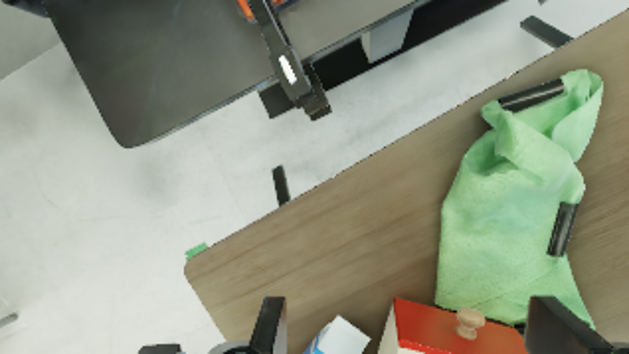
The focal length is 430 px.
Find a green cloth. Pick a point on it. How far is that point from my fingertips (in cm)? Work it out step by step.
Where the fingertips would meet: at (400, 304), depth ≈ 16.8 cm
Green cloth: at (515, 206), depth ≈ 34.6 cm
Ahead = object depth - fingertip depth = 34.6 - 16.8 = 17.8 cm
Right of the fingertips ≈ 12.6 cm
Down from the fingertips ≈ -5.0 cm
Distance = √(ahead² + right² + down²) = √(17.8² + 12.6² + (-5.0)²) = 22.4 cm
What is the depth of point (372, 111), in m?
1.060
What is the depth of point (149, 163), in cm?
115.8
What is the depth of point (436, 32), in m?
0.941
